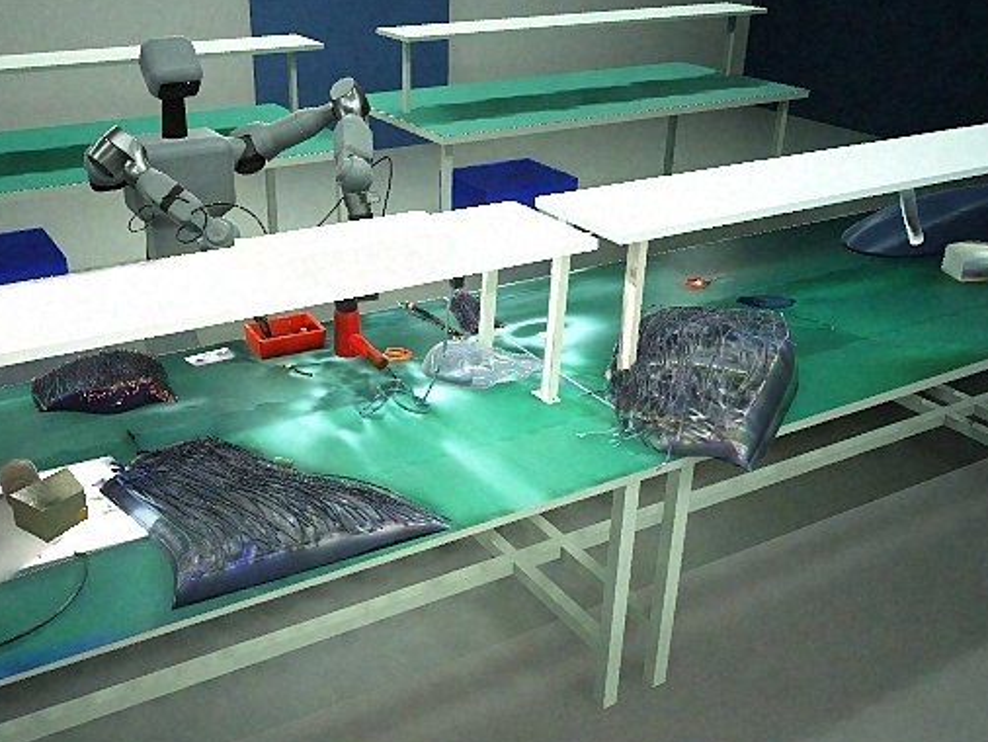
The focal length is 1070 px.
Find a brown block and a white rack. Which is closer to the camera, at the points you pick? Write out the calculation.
Brown block: at (22, 491), depth ≈ 205.5 cm
White rack: at (559, 288), depth ≈ 243.1 cm
Comparison: 205.5 < 243.1
Closer: brown block
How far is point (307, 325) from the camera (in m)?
2.902
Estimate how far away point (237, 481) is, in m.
2.135
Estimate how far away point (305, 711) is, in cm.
267.4
